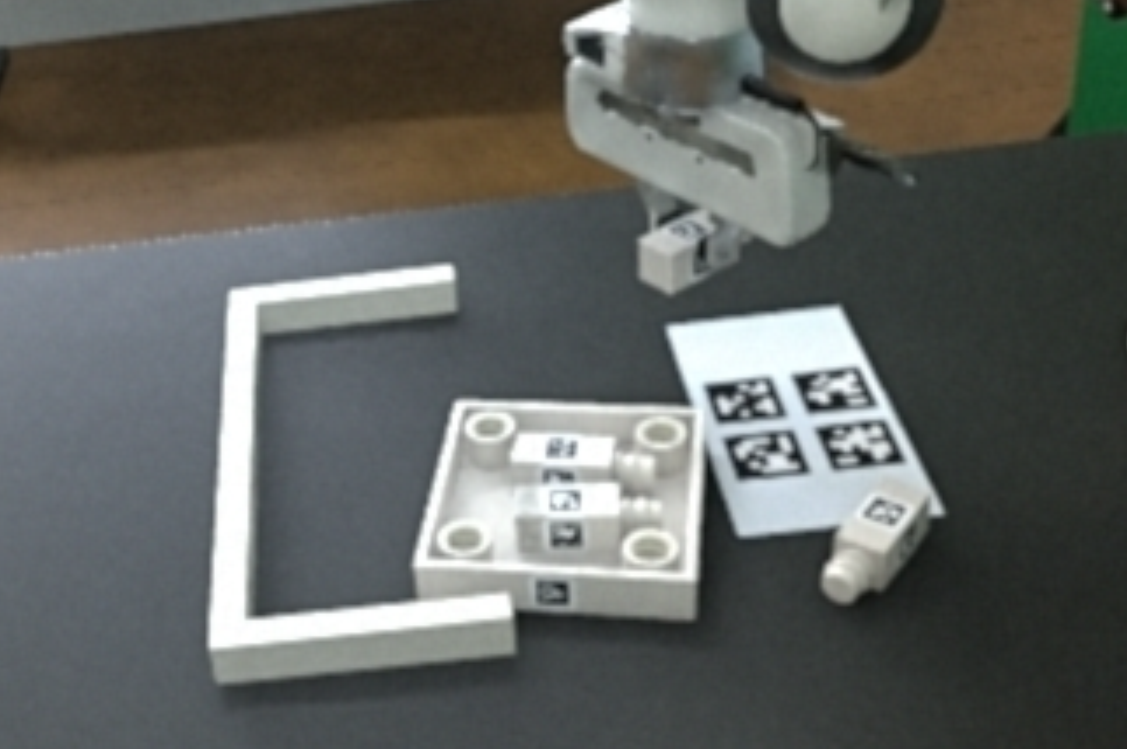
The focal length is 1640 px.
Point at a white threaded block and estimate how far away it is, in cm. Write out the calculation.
Pixel: (880, 547)
Endpoints: (847, 520), (902, 562)
Size in pixels = sqrt((902 - 847)^2 + (562 - 520)^2) = 69 px
Real size: about 4.0 cm
Distance = focal length * real size / size in pixels = 1640 * 4.0 / 69 = 95.1 cm
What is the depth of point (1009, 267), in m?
1.200
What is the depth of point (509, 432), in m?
1.061
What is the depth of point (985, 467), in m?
1.025
